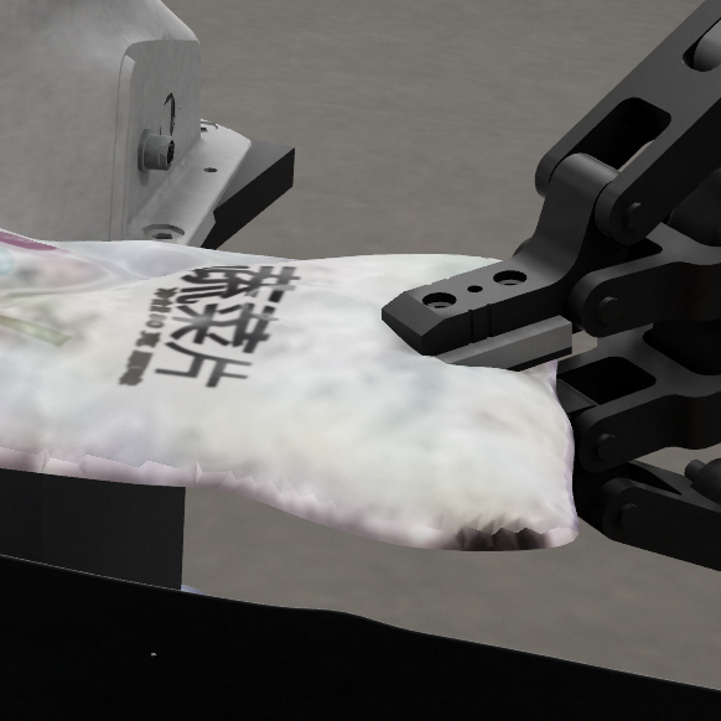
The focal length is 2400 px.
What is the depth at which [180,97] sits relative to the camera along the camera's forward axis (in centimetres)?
99.9

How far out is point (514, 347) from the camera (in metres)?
0.446

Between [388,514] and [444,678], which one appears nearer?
[388,514]

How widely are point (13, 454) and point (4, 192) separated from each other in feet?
1.563

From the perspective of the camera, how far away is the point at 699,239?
47.2cm

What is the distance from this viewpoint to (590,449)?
46.6cm

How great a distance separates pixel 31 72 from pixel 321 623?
27.3cm

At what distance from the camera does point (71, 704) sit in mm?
668

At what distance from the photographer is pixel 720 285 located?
0.460 metres

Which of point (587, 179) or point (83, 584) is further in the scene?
point (83, 584)

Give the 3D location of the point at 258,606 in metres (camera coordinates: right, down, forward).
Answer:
(-0.031, 0.074, 0.724)

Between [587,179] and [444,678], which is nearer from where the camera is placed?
[587,179]

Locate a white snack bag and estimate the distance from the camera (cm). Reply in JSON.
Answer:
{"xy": [357, 444], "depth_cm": 42.0}

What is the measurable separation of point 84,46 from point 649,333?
1.455ft

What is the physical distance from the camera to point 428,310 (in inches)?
17.47

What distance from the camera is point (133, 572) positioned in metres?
1.019

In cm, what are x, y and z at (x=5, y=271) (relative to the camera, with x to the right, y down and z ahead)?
(-7.0, -1.7, 47.2)

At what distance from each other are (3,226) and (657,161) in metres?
0.490
